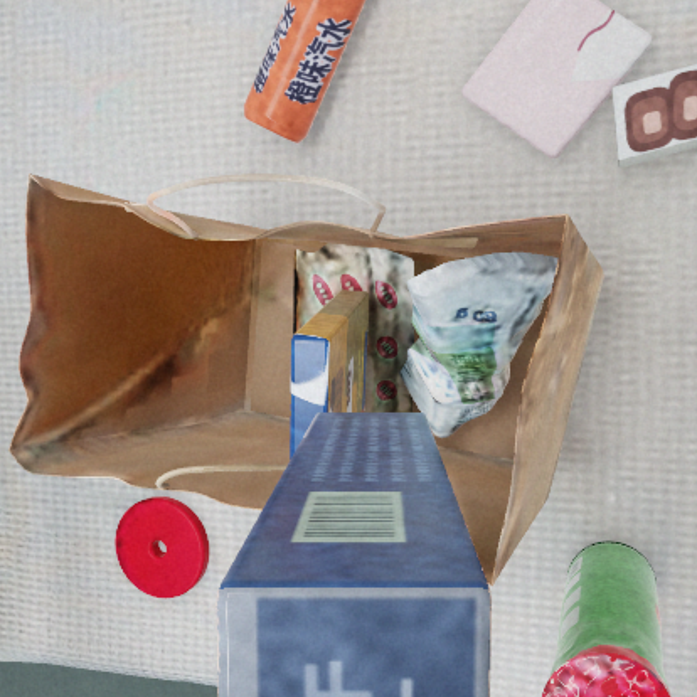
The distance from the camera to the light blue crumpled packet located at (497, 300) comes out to 18.9 inches.
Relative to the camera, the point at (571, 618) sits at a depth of 18.9 inches.
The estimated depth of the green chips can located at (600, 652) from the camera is 15.9 inches.
